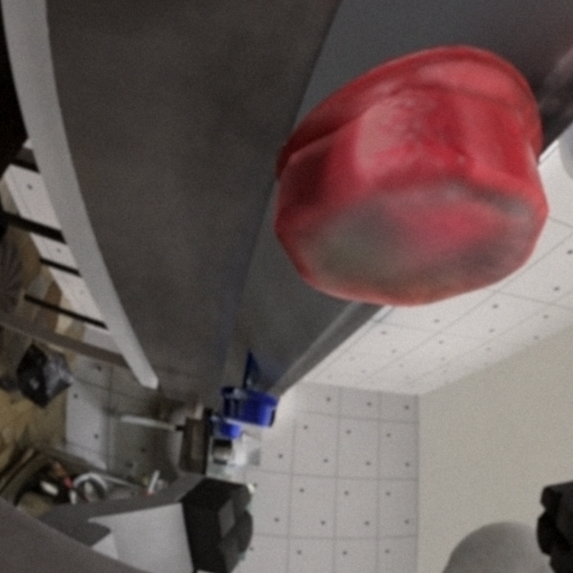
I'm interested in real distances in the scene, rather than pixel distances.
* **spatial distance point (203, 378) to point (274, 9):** 523 mm
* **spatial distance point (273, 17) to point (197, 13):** 25 mm
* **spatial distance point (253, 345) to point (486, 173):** 253 mm
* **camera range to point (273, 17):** 100 mm
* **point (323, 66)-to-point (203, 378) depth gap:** 458 mm
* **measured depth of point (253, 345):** 282 mm
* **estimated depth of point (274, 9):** 97 mm
